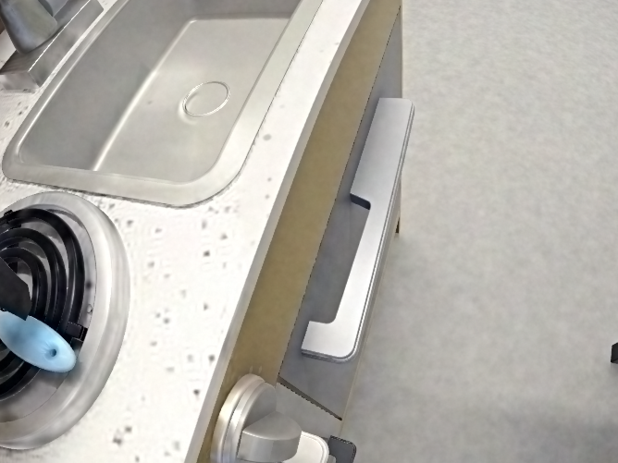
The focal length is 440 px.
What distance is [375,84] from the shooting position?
1.183ft

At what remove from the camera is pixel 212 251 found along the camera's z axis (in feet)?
0.615

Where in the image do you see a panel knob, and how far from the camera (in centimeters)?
(266, 433), 18.1 centimeters

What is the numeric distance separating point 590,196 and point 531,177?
140mm

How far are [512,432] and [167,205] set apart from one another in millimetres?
688

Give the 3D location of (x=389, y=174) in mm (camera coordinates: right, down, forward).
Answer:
(64, -46, 350)

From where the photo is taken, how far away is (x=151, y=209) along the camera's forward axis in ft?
0.671

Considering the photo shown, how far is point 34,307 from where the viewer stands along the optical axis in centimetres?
16.8

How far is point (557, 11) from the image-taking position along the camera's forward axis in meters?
1.111

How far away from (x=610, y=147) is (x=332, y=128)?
3.013 feet

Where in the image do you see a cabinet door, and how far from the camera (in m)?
(372, 193), 0.344 m

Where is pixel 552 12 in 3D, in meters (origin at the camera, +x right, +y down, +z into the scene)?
(0.741, -0.691, 1.110)

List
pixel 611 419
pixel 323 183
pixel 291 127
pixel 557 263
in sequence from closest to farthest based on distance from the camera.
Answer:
pixel 291 127 < pixel 323 183 < pixel 611 419 < pixel 557 263

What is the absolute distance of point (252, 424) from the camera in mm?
188

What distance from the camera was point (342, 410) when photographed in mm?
583

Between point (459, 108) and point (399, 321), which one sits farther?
point (459, 108)

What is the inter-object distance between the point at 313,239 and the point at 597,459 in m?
0.695

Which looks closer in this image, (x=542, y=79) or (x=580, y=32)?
(x=542, y=79)

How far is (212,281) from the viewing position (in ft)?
0.593
